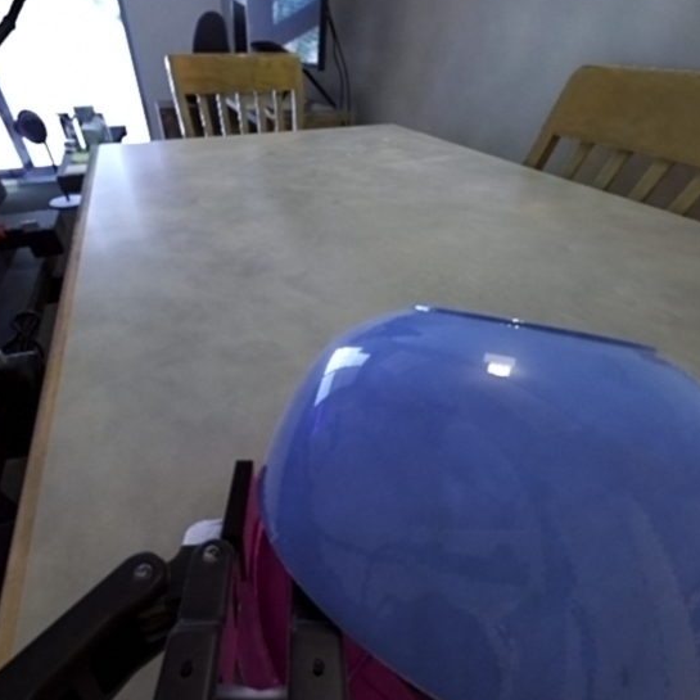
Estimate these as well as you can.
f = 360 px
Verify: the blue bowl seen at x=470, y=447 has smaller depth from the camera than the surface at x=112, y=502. yep
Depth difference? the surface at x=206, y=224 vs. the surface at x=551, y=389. 36.4 centimetres
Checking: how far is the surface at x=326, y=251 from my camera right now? 40.8 centimetres
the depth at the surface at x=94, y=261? 34.8 centimetres
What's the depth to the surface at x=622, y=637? 6.6 centimetres
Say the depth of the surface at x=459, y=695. 6.7 centimetres
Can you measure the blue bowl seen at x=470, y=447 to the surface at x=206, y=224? 46.0 centimetres
